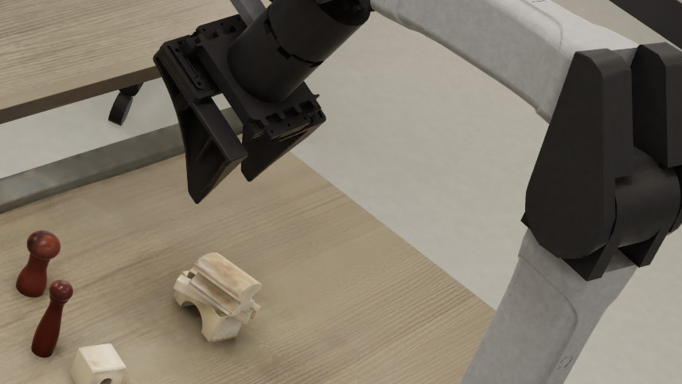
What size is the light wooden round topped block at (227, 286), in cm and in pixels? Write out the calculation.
Real size ≈ 6.3 cm
Endpoints: (194, 263), (253, 305)
Size in the image = √((253 - 194)² + (305 - 263)²) = 72 px
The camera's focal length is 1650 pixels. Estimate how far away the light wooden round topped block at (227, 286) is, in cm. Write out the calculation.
Depth = focal length · real size / size in the image = 1650 · 6.3 / 72 = 144.4 cm
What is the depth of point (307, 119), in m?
1.257
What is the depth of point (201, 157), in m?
1.249
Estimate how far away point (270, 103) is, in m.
1.231
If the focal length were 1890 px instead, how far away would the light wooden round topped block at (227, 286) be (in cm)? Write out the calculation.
Depth = focal length · real size / size in the image = 1890 · 6.3 / 72 = 165.4 cm
